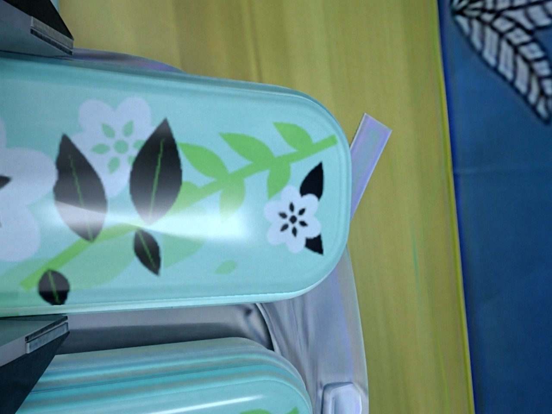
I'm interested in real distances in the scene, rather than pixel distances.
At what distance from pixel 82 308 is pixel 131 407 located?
0.041 m

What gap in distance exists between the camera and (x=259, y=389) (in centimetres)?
17.9

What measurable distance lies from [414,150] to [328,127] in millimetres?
171

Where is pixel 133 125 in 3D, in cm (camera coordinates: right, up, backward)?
(-4.0, 2.3, -13.9)

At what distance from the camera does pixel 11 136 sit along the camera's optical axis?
0.415ft

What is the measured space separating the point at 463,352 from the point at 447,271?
0.061 meters

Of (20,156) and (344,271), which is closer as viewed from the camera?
(20,156)

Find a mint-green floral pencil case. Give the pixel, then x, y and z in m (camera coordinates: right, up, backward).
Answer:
[125, 206], at (-0.043, 0.000, -0.138)

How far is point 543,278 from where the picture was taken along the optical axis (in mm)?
293

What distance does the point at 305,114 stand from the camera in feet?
0.532

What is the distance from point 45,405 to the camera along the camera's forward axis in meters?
0.152

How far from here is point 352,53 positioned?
0.296m

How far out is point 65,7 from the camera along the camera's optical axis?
226 millimetres

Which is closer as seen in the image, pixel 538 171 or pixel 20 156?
pixel 20 156

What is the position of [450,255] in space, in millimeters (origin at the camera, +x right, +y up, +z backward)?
(121, -33, -338)

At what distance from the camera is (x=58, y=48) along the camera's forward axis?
0.460ft

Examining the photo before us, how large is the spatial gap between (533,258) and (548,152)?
2.58 inches

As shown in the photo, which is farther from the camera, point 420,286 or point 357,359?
point 420,286
